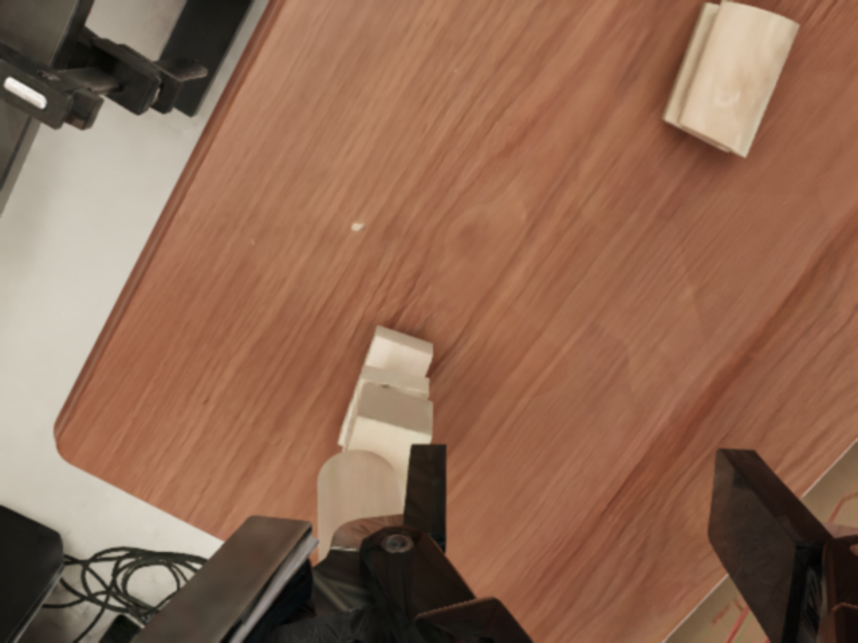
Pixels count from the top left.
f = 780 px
Give me the fingertip distance to the wooden block at (727, 109). Give it in cm. A rough figure will do. Spell it out. Nineteen centimetres.
How far does the TCP still need to travel forward to reach the level of the flat block at (409, 383)? Give it in cm. A rough figure will do. Spell it out. Fifteen centimetres.
Give the along-axis distance from the fingertip plane to pixel (664, 212). Give it in cm. A rough figure will do. Spell it out. Twenty centimetres.
